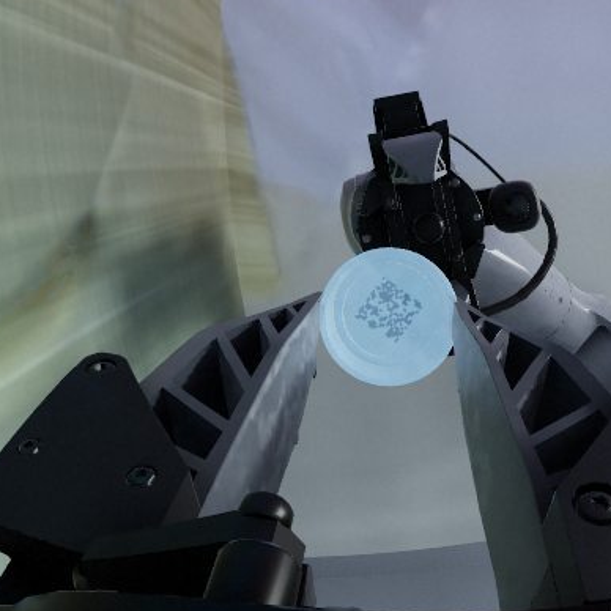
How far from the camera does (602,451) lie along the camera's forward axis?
4.8cm

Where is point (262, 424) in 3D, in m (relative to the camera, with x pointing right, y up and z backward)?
(-0.007, -0.018, -0.076)

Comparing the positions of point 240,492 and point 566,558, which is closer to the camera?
point 566,558

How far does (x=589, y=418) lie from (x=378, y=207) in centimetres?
20.2

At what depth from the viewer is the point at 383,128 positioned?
0.253 m

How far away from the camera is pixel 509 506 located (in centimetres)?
6.1

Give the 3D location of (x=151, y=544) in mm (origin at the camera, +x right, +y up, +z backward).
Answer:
(-12, -17, -33)

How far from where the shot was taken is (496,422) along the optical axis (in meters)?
0.070

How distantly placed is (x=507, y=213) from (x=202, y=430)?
239 millimetres

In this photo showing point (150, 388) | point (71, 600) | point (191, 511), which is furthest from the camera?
point (150, 388)

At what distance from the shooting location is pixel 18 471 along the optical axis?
1.92 inches

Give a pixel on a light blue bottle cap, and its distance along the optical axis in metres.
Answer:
(383, 301), 0.127 metres

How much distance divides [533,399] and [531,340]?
0.043 feet

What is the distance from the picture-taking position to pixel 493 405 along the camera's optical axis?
0.073 meters

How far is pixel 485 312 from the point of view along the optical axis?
0.315 m

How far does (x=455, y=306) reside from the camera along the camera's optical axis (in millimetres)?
110

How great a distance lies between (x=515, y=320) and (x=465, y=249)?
0.688ft
